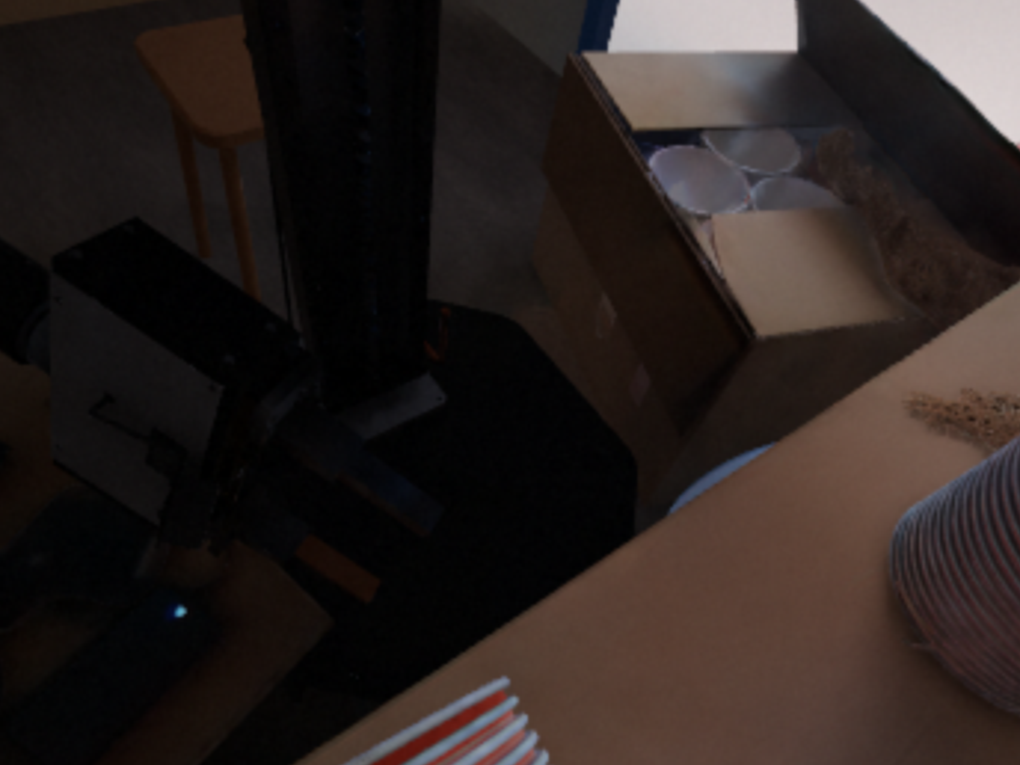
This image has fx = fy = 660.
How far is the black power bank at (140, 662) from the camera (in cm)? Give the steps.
Physical size ~ 7.4 cm
Edge pixels: (109, 631), (174, 696)
Apparent size = sqrt((174 - 109)**2 + (696 - 631)**2) = 92 px
Depth = focal length * physical size / apparent size = 660 * 7.4 / 92 = 53.1 cm
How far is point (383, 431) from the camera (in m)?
0.847
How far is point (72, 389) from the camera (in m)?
0.293
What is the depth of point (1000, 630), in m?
0.379
